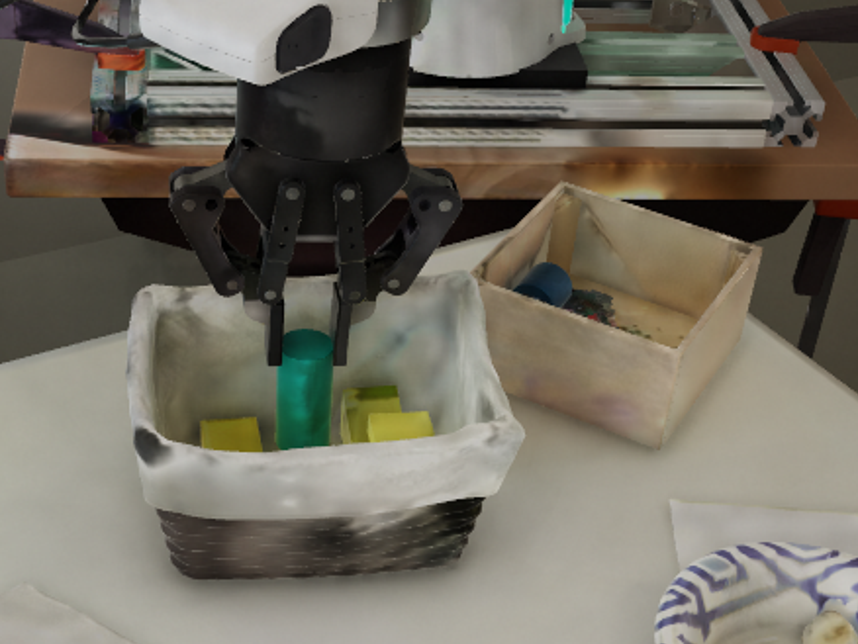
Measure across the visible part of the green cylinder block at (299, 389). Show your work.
Actual size ≈ 2.8 cm
Opposite edges: (276, 389), (333, 389)
Size in the image = 333 − 276 = 57 px
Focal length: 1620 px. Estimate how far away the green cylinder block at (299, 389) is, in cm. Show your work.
Distance = focal length × actual size / size in the image = 1620 × 2.8 / 57 = 79.6 cm
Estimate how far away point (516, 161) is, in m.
1.106
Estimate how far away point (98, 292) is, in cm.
227.5
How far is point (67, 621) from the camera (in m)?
0.752
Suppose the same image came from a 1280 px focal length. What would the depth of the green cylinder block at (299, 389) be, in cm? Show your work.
Distance = focal length × actual size / size in the image = 1280 × 2.8 / 57 = 62.9 cm
